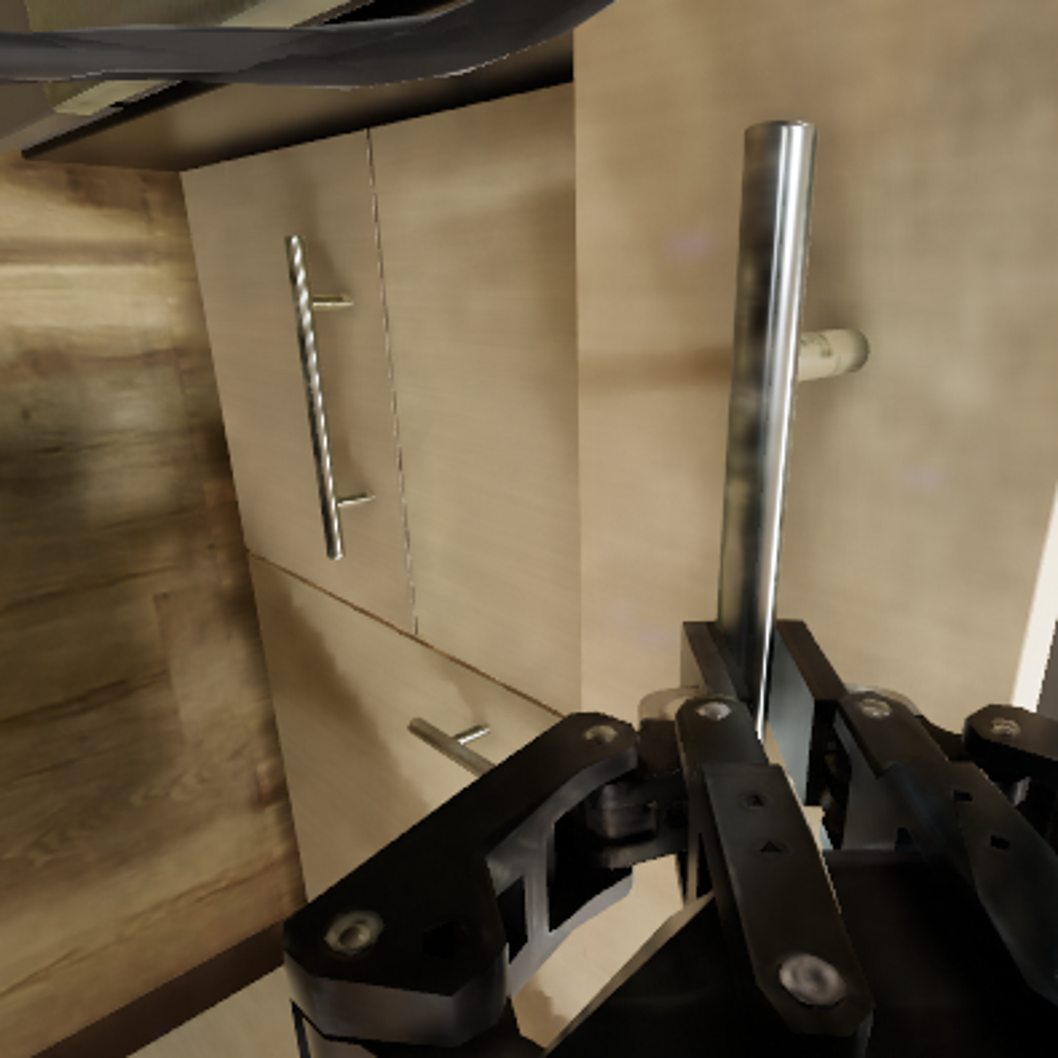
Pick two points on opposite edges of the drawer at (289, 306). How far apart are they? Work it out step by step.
Real size: about 31.2 cm
Endpoints: (275, 150), (316, 583)
Size in the image = sqrt((316 - 275)^2 + (583 - 150)^2) = 435 px
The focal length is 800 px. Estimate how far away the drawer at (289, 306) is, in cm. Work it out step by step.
Depth = focal length * real size / size in the image = 800 * 31.2 / 435 = 57.4 cm
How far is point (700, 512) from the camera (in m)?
0.204
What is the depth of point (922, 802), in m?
0.097
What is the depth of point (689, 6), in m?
0.169
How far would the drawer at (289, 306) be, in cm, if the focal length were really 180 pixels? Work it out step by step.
Depth = focal length * real size / size in the image = 180 * 31.2 / 435 = 12.9 cm
